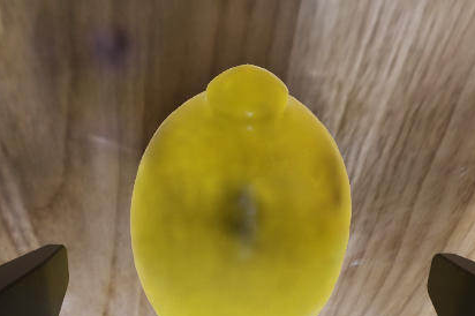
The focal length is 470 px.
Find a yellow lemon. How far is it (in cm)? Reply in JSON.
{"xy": [247, 251], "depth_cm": 9.5}
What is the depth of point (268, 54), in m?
0.126
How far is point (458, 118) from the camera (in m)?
0.149
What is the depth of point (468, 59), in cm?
13.4
